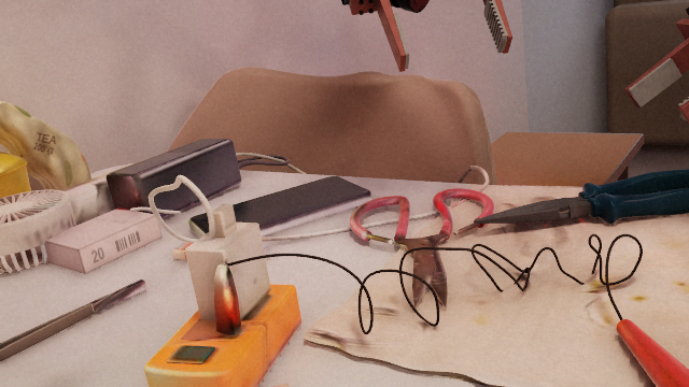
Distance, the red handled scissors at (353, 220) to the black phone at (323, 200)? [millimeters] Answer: approximately 73 mm
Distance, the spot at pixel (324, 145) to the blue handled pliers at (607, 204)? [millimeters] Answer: approximately 519 mm
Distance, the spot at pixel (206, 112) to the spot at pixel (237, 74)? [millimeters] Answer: approximately 68 mm
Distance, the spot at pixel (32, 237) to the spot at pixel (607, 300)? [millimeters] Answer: approximately 471 mm
